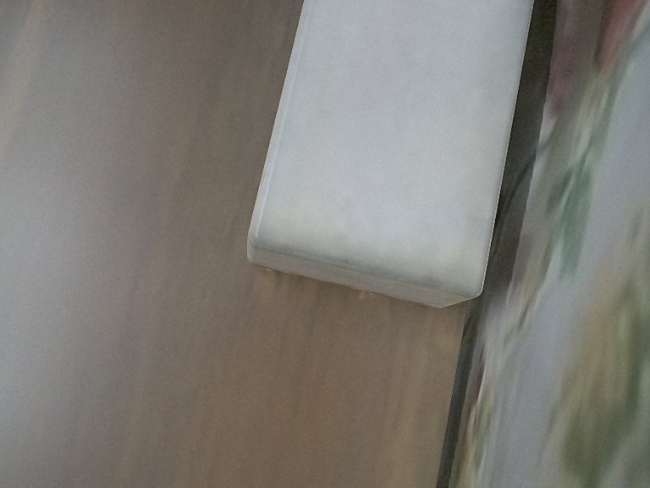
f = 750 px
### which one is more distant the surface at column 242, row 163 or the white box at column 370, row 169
It's the surface at column 242, row 163.

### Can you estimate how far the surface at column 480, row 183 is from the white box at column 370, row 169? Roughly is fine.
3 cm

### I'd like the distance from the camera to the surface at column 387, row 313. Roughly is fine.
Depth: 26 cm.

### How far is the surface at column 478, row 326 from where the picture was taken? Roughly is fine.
About 28 cm.

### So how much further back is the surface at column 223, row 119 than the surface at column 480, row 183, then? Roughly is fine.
Estimated 5 cm.

